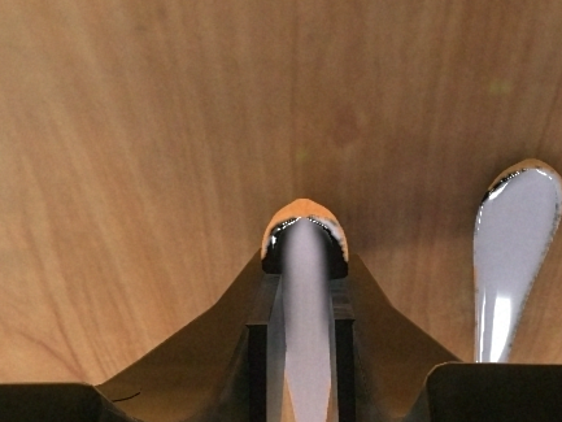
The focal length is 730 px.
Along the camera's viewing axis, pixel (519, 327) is 18.3 cm out.
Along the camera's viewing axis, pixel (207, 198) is 14.8 cm out.
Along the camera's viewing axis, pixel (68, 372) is 20.4 cm out.
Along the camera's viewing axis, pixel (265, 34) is 11.7 cm out.
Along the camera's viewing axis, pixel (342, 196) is 14.6 cm out.
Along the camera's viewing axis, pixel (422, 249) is 15.9 cm out.
